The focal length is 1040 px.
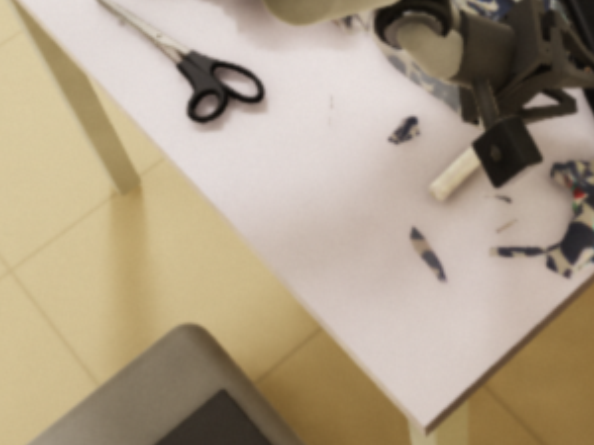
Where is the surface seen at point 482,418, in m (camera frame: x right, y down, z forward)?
(0.283, 0.298, 1.600)

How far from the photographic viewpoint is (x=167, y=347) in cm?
150.8

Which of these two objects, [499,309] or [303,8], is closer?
[303,8]

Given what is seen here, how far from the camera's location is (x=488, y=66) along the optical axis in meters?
0.786

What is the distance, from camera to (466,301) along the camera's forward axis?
0.831 meters

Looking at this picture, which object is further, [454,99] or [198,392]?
[198,392]

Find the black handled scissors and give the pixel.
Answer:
[197,66]

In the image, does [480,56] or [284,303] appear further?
[284,303]

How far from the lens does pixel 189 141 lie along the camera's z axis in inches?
37.13

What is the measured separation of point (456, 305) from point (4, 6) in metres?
1.580

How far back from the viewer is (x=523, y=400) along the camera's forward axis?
1.603 metres

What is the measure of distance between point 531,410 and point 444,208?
0.814m

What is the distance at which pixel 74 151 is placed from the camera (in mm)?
1946

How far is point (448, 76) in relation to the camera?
78.5 cm

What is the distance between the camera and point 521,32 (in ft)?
2.593

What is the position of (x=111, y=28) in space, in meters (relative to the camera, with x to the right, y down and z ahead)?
(-0.180, -0.189, 1.020)

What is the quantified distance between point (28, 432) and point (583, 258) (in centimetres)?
112.4

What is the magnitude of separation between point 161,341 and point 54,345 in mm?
318
